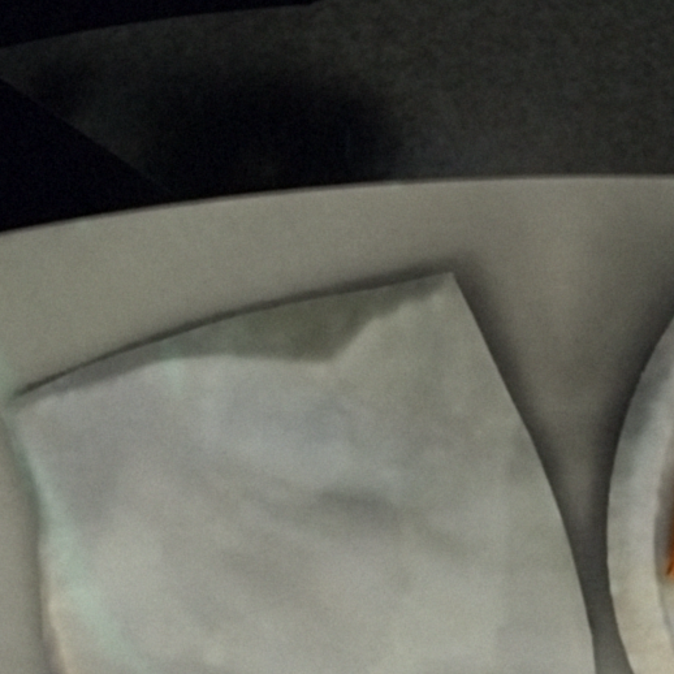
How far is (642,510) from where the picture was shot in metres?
0.16

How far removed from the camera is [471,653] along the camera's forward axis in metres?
0.18

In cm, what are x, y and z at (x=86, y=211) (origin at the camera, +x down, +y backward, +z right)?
(-11.4, -69.7, -21.5)

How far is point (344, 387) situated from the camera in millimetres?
186

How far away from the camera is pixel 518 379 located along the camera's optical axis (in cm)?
18.4

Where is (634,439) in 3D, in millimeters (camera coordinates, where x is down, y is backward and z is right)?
(20, -165, 62)

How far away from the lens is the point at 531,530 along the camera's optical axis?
178 mm

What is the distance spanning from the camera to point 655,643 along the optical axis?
0.528 feet

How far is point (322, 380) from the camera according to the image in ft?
0.61

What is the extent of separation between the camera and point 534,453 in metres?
0.18

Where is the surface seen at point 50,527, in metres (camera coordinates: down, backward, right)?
(0.044, -0.190, -0.070)

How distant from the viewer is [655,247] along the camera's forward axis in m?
0.18
